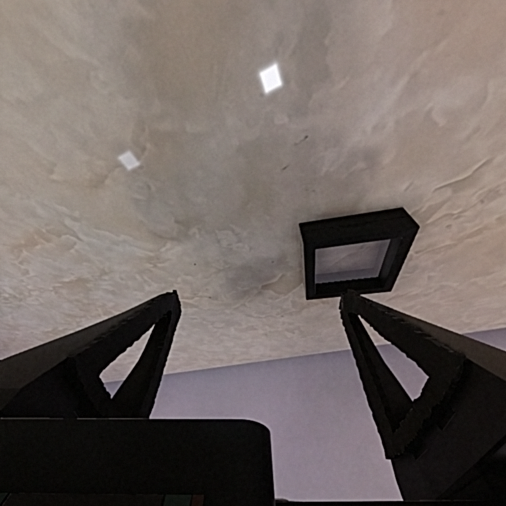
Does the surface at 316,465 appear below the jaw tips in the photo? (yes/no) Yes.
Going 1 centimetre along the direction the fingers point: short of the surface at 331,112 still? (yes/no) Yes.
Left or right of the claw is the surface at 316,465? right
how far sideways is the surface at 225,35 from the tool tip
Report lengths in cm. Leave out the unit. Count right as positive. -1.5
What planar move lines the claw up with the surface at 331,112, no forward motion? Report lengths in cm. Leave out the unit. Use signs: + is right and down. +3.6, -9.3
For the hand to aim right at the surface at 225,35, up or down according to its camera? up
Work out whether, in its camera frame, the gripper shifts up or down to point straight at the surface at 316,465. down
